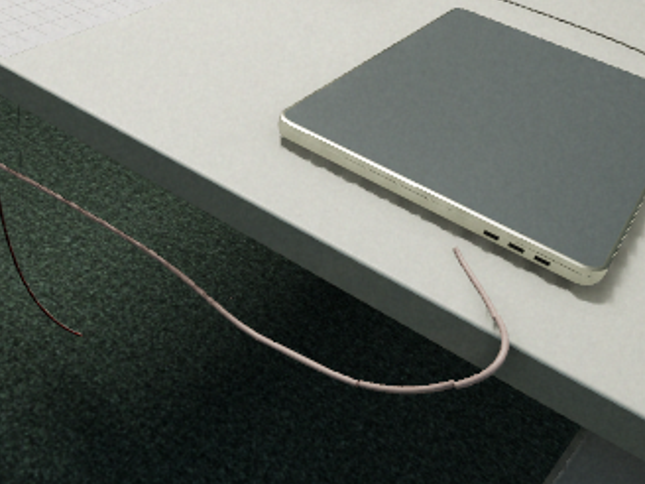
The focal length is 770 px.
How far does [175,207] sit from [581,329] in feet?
4.25

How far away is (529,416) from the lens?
4.514 ft

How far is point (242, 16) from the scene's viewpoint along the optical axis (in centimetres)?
62.7

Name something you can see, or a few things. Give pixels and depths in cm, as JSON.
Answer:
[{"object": "laptop", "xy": [547, 185], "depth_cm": 47.9}]

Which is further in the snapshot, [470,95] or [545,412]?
[545,412]

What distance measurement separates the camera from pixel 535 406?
1.40 m

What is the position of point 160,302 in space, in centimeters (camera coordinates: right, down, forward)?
(-29.9, 11.0, 138.7)

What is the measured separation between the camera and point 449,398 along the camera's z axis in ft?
4.48

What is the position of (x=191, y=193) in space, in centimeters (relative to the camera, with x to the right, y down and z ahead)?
(-7.8, -2.9, 45.2)

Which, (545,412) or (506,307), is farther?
(545,412)

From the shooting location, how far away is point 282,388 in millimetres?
1294

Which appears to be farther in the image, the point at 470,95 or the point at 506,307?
the point at 470,95

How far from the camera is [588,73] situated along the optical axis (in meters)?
0.64

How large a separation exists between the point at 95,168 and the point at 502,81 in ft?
4.10

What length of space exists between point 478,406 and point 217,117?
100.6 cm

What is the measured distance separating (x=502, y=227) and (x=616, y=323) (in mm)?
76

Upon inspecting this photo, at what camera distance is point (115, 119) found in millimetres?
465

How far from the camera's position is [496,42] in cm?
65.0
